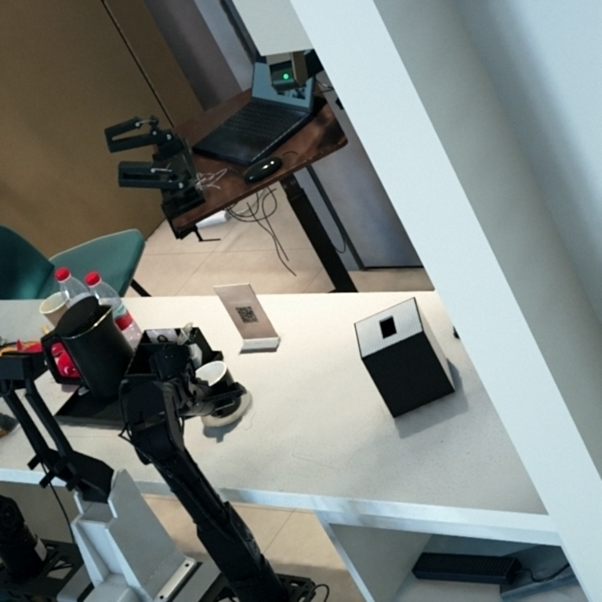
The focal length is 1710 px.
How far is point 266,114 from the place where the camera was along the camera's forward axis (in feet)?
15.591

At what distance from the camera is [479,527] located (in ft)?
9.799

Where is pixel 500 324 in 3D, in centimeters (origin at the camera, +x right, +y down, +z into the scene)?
(28.9, 3.5, 248.0)

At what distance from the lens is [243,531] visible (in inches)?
116.50

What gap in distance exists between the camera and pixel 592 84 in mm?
2297

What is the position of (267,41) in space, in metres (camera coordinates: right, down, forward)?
(-0.053, -0.409, 2.704)

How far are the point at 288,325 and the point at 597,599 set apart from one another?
1121mm

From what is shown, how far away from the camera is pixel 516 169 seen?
243.4 centimetres

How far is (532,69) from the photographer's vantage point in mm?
2334

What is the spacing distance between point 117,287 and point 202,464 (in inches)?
67.13

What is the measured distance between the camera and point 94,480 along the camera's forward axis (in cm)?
312.3

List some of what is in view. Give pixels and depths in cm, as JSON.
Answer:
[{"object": "black bin", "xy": [395, 372], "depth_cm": 319.8}, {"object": "black kettle", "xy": [75, 330], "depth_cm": 369.3}, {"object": "black socket strip", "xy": [453, 565], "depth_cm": 331.8}, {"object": "pink sign", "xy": [245, 299], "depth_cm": 363.0}]

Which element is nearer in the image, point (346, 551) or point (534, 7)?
point (534, 7)

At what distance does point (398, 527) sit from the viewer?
10.248 ft

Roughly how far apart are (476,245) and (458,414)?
82.6 centimetres

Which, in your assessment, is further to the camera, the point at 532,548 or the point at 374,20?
the point at 532,548

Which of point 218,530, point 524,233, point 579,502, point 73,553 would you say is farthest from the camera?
point 73,553

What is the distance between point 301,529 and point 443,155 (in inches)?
92.31
